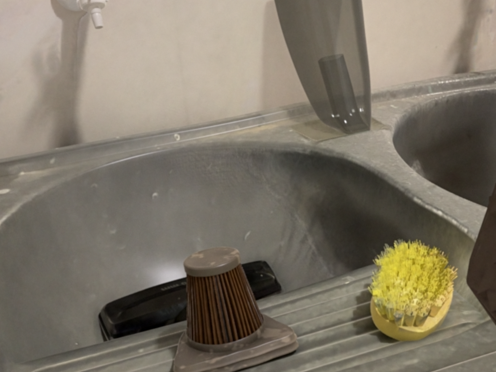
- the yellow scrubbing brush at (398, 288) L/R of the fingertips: right
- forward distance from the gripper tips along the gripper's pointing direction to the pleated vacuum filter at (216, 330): 26.1 centimetres
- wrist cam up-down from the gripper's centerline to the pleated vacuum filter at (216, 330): down 23.2 centimetres
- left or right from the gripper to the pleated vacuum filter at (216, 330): left
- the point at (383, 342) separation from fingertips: 38.3 centimetres
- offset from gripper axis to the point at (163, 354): left 6.7 centimetres, then down 28.2 centimetres
